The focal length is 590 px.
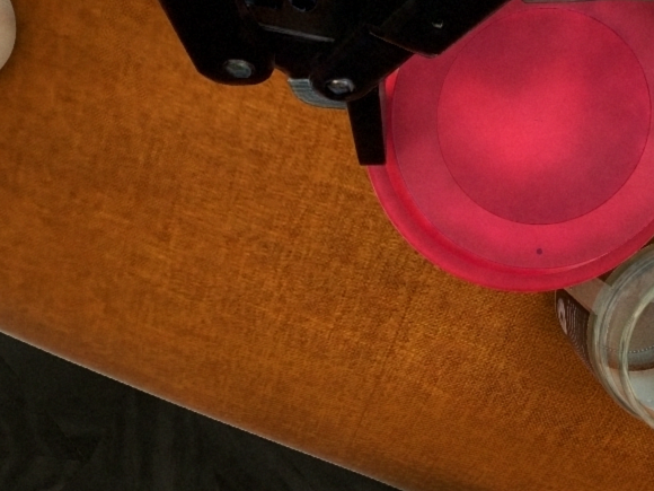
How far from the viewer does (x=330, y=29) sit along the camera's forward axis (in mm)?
109

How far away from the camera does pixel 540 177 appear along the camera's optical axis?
14.9 centimetres

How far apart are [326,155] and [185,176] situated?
83 mm

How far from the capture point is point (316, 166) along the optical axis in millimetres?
336

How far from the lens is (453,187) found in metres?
0.15

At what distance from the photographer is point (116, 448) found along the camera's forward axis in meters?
0.92

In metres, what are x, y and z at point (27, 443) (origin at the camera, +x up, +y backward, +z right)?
(-0.301, -0.945, -0.449)

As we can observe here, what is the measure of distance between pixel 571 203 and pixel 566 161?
0.036 feet

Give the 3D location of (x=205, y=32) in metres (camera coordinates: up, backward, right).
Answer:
(0.035, -0.099, -0.019)

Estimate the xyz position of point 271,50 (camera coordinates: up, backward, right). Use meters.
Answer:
(0.035, -0.108, -0.009)

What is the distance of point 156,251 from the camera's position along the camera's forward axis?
1.197 ft

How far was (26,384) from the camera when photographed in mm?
928

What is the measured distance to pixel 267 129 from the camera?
1.111 feet

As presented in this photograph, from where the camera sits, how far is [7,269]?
1.307 ft

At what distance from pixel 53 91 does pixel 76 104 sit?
1.4 cm

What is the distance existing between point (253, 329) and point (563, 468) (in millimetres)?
211

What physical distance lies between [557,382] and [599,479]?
7.3 centimetres

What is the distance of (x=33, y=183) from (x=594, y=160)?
0.33 meters
